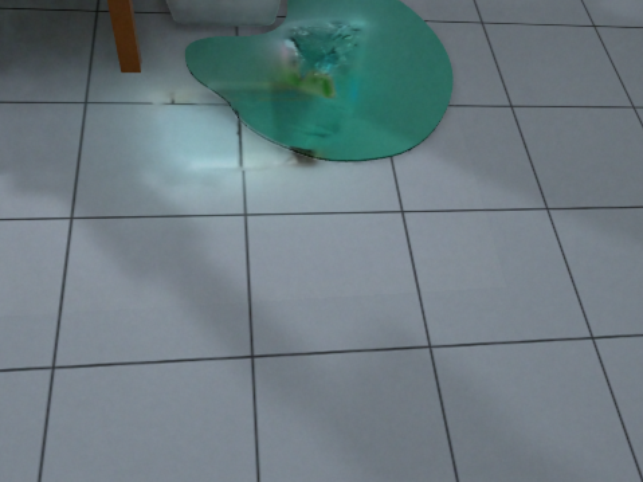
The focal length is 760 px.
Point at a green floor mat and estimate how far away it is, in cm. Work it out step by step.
Pixel: (318, 95)
Edges: (195, 80), (453, 80)
Span in the image = 453 − 195 = 258 px
Actual span ≈ 56.8 cm
Depth = focal length × actual span ÷ span in the image = 760 × 56.8 ÷ 258 = 167.3 cm
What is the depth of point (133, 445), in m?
1.129
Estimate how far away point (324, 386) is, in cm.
123.0
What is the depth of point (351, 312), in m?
1.322
